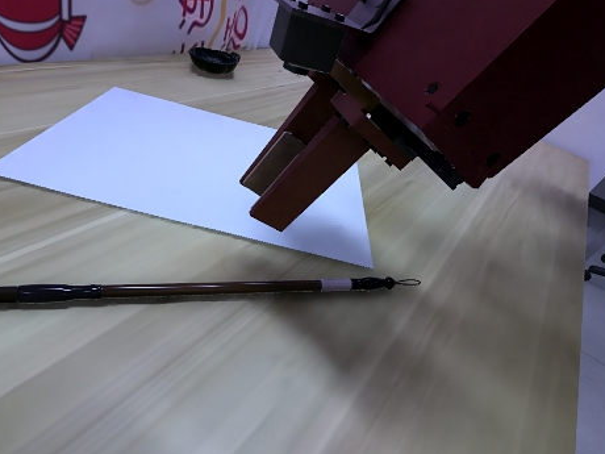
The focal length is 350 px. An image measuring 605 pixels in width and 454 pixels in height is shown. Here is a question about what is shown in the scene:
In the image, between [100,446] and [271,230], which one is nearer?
[100,446]

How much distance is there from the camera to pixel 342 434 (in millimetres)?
161

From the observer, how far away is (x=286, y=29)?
142mm

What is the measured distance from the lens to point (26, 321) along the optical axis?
0.514 ft

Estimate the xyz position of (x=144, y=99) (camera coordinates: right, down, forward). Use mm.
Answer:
(-181, -141, 389)

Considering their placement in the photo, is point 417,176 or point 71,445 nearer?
point 71,445

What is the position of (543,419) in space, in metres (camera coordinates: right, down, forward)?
(0.136, 0.111, 0.205)

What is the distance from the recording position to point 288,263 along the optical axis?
24.7 centimetres

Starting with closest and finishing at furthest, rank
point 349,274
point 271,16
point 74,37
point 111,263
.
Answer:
point 111,263
point 349,274
point 74,37
point 271,16

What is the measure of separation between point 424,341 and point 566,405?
0.09 metres

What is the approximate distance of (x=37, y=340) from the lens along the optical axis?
15.1cm

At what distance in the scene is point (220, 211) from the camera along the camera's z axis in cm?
26.8

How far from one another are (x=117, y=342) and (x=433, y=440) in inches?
6.59

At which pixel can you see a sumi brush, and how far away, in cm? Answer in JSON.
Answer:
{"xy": [61, 290], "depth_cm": 16.5}

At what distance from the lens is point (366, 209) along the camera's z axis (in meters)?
0.34

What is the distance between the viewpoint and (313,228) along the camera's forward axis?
28.4cm

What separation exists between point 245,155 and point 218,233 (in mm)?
124

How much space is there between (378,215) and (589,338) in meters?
1.68

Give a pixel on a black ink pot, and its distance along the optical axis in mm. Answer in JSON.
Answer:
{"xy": [225, 67], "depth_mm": 509}
